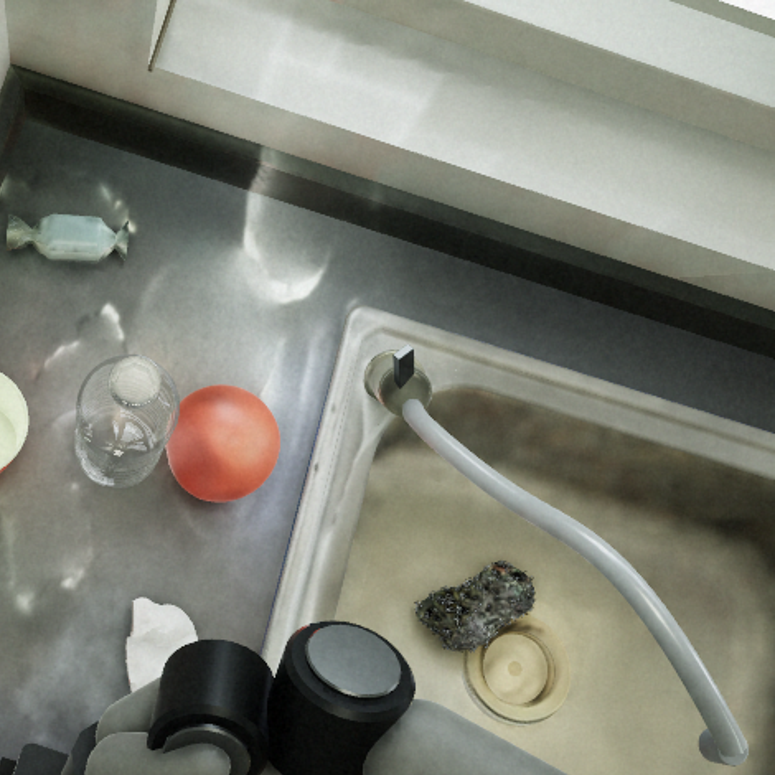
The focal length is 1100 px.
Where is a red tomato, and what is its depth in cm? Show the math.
Position in the image: (210, 467)
Edge pixels: (205, 499), (243, 389)
Size in the image = √((243 − 205)² + (499 − 389)²) = 116 px
Physical size ≈ 8.1 cm
Distance from the camera = focal length × physical size / size in the image = 1100 × 8.1 / 116 = 76.8 cm
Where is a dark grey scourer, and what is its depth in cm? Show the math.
Position in the image: (457, 610)
Edge pixels: (433, 631), (532, 584)
Size in the image = √((532 − 433)² + (631 − 584)²) = 110 px
Physical size ≈ 10.0 cm
Distance from the camera = focal length × physical size / size in the image = 1100 × 10.0 / 110 = 100.0 cm
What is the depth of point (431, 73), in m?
0.78
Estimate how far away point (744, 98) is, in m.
0.76
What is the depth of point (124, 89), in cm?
78.9
